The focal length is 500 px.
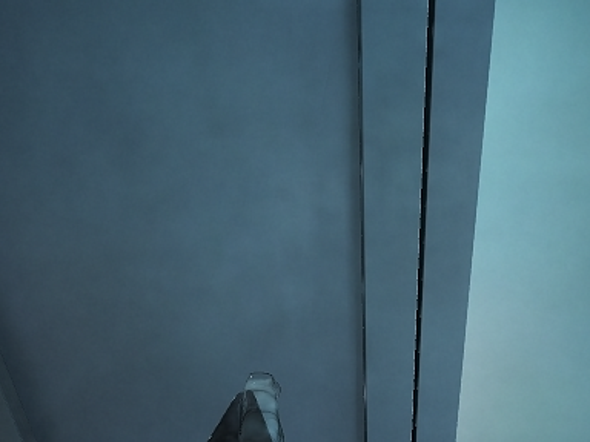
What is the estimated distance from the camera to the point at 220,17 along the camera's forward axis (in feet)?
0.706

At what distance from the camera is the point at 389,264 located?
253 millimetres

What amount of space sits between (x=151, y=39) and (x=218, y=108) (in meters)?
0.040

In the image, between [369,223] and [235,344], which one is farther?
[235,344]

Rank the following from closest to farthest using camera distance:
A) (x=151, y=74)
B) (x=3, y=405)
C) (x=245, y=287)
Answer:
(x=151, y=74), (x=245, y=287), (x=3, y=405)

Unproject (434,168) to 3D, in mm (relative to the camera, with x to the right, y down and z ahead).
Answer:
(64, -25, 231)

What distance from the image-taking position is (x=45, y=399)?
0.307m

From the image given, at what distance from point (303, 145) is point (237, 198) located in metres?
0.043

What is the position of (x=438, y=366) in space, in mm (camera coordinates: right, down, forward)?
(81, 82, 280)

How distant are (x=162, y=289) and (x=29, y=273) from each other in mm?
69

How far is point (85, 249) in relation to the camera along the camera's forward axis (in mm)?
263

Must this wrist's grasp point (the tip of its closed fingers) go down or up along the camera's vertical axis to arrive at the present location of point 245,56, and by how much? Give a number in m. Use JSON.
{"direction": "up", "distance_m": 0.114}

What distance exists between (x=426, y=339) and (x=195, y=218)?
0.139 m

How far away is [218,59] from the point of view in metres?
0.222

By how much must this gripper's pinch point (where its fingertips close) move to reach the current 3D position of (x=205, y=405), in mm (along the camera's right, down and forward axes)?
(-44, 71, 199)

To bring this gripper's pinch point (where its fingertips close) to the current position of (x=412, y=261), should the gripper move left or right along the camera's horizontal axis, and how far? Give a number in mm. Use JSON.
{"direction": "right", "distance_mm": 70}

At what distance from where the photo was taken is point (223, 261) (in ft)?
0.871

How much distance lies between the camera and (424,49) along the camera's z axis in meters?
0.209

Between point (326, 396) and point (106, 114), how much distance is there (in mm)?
200

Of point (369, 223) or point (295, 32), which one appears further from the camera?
point (369, 223)

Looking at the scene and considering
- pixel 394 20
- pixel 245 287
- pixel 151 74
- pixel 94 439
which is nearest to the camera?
pixel 394 20

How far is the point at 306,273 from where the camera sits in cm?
26.8

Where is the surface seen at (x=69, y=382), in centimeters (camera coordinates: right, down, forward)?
(-13.2, 9.5, 30.1)

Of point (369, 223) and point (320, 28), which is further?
point (369, 223)

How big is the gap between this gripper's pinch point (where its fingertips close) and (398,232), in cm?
15.3

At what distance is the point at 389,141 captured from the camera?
8.89 inches
